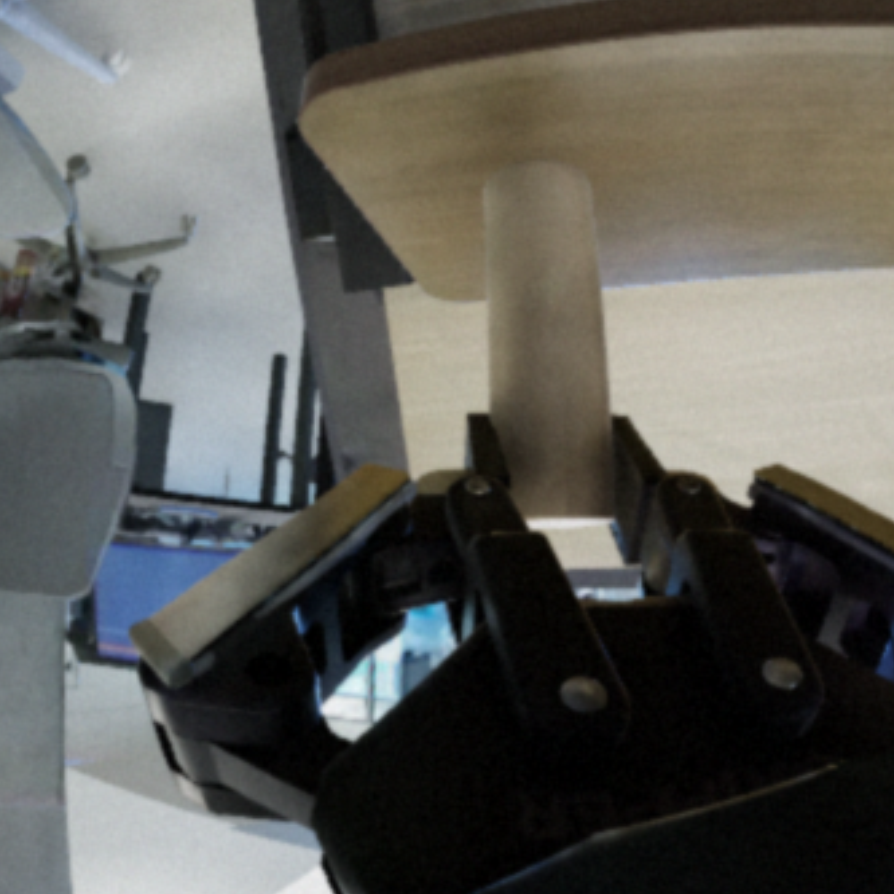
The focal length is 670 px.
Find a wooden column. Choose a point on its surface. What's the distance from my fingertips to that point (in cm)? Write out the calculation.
Where the fingertips would meet: pixel (543, 448), depth ≈ 16.8 cm
Wooden column: pixel (557, 420), depth ≈ 14.4 cm
Ahead = object depth - fingertip depth = 14.4 - 16.8 = -2.4 cm
Right of the fingertips ≈ -0.1 cm
Down from the fingertips ≈ -0.8 cm
Straight-line distance = √(ahead² + right² + down²) = √((-2.4)² + (-0.1)² + (-0.8)²) = 2.5 cm
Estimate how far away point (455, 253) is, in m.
0.256
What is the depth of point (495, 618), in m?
0.082
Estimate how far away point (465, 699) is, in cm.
7.5
